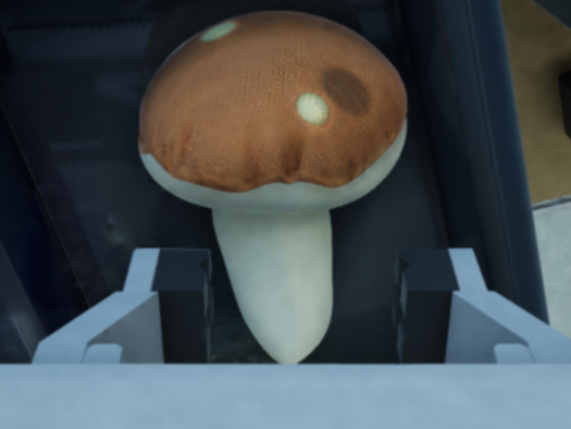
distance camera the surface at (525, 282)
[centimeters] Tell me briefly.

The surface at (525, 282) lies at roughly 20.0 cm from the camera.

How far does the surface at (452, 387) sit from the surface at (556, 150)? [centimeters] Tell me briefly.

The 3D distance between the surface at (556, 150) and the surface at (452, 387) comes to 73.3 cm.

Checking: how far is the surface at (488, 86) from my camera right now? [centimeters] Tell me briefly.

Measured from the camera, the surface at (488, 86) is 17.8 cm away.

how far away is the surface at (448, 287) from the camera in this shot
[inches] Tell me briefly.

The distance from the camera to the surface at (448, 287) is 6.6 in.

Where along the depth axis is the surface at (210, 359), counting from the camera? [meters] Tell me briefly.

From the lens, the surface at (210, 359) is about 0.234 m away.

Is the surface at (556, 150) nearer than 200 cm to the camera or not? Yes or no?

yes

